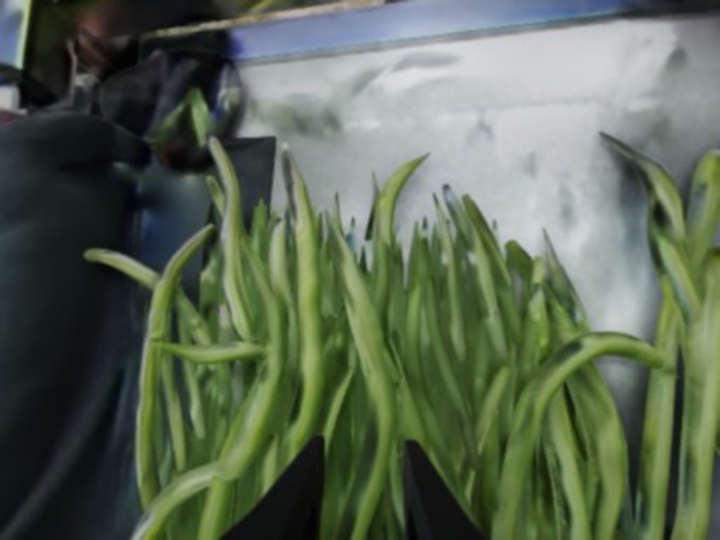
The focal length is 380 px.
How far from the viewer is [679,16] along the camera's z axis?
6.97 inches

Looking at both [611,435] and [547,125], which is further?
[547,125]

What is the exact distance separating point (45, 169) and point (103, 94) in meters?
0.072

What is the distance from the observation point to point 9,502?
15.6cm

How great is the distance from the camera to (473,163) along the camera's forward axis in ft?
0.619

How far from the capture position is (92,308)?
18.4cm

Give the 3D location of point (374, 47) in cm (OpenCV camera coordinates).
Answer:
(0.8, -12.2, 20.8)

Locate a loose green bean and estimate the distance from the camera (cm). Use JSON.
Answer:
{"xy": [349, 526], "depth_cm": 11.9}

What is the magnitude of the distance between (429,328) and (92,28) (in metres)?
0.231

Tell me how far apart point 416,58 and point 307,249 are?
135 mm

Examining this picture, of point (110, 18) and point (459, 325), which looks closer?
point (459, 325)

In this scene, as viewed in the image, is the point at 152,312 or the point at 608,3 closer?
the point at 152,312

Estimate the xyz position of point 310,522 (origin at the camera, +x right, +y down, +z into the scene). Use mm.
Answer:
(-11, 58, 86)

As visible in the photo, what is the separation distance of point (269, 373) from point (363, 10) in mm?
201

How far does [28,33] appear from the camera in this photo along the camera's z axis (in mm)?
179

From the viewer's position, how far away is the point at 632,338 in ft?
0.444

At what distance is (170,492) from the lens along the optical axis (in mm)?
138

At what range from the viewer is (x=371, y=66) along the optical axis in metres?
0.206
